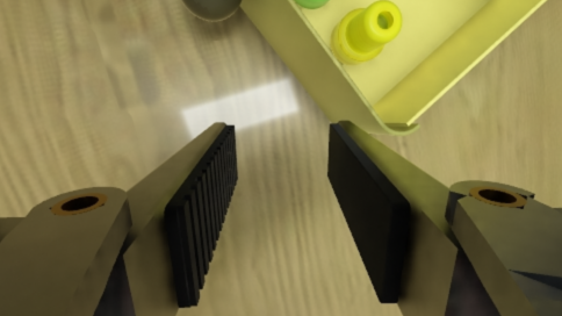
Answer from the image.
The distance from the camera to the yellow stepped cylinder at 362,33 is 14.0 centimeters.
The camera's distance to pixel 394,48 is greater than its distance to pixel 204,166 by 11.1 centimeters.
The real-world distance between pixel 374,9 and the yellow stepped cylinder at 362,33 is approximately 1.0 centimeters.
The distance from the camera to pixel 200,180 is 6.1 centimeters.
The depth at pixel 204,213 is 6.3 centimeters.
Pixel 374,9 lies at roughly 13.5 centimeters from the camera.
